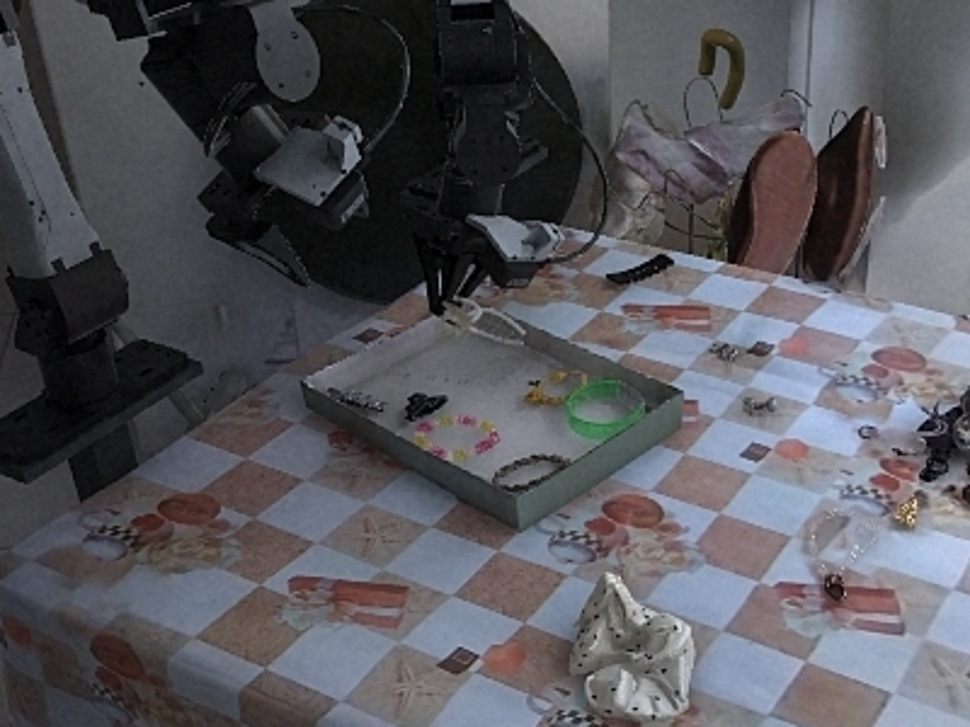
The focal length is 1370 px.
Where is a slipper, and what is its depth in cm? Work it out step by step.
Pixel: (769, 207)
Opposite edges: (739, 187), (810, 210)
Size in pixels = √((810 − 739)² + (210 − 187)²) = 75 px
Actual size ≈ 9.9 cm
Depth = focal length × actual size ÷ size in pixels = 1370 × 9.9 ÷ 75 = 180.8 cm
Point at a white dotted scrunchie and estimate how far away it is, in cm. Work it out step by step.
Pixel: (619, 624)
Opposite edges: (574, 641), (693, 655)
Size in pixels = √((693 − 574)² + (655 − 641)²) = 120 px
Actual size ≈ 8.7 cm
Depth = focal length × actual size ÷ size in pixels = 1370 × 8.7 ÷ 120 = 99.3 cm
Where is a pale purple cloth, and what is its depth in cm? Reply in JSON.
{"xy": [735, 134], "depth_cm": 194.4}
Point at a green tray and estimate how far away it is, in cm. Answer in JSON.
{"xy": [478, 376], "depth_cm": 132.9}
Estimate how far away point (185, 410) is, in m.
1.990
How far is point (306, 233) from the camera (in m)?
2.004
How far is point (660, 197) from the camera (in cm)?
197.7
